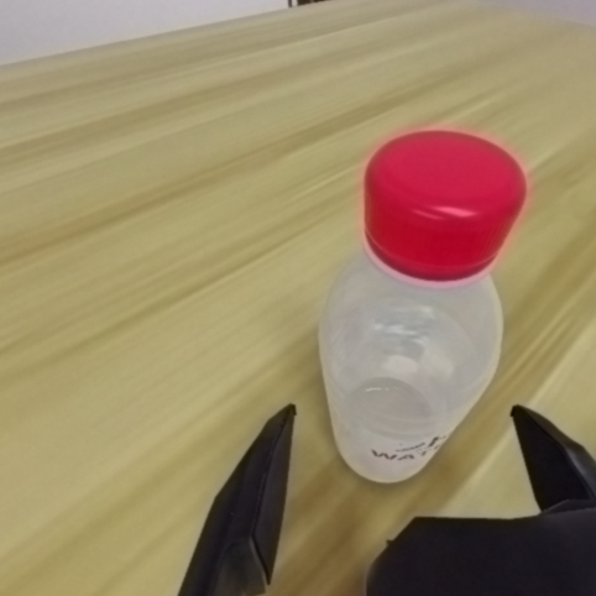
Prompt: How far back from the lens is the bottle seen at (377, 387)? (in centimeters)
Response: Its depth is about 8.1 centimeters.

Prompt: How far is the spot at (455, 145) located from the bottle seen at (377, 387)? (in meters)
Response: My estimate is 0.059 meters.

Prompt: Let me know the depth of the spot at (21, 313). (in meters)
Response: 0.294 meters or so.

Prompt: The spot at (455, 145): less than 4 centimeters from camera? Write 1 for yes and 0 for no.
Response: 0

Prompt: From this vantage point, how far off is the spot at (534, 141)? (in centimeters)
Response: About 36.3 centimeters from the camera.

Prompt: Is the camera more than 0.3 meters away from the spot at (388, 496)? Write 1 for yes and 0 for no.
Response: 0

